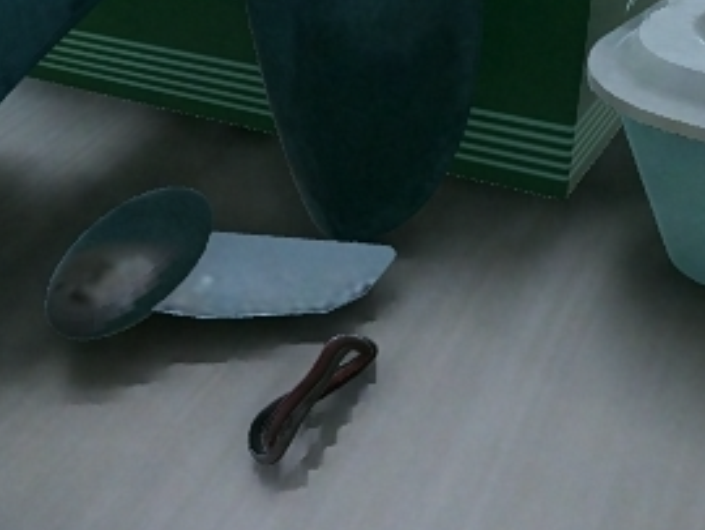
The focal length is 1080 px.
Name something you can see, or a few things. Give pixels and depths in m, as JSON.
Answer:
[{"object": "dark brown hair tie", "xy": [322, 377], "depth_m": 0.195}]

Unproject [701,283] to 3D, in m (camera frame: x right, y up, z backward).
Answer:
(0.071, -0.004, -0.240)

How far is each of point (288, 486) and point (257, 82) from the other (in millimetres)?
135

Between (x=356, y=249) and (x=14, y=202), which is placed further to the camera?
(x=14, y=202)

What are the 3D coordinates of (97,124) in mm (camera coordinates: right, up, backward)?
(-74, 41, -308)

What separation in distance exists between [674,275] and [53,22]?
0.458 feet

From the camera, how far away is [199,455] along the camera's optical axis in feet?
0.643

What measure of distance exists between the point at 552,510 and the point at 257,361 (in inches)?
2.52

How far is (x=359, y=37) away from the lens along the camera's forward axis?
226mm

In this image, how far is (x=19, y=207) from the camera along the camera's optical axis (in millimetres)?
269

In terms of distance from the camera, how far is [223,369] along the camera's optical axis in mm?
216

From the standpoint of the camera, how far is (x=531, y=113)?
0.259 m

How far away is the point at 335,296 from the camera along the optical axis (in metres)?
0.225

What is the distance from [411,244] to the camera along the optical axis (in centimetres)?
25.4

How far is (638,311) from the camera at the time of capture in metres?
0.233

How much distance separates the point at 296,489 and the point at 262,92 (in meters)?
0.135
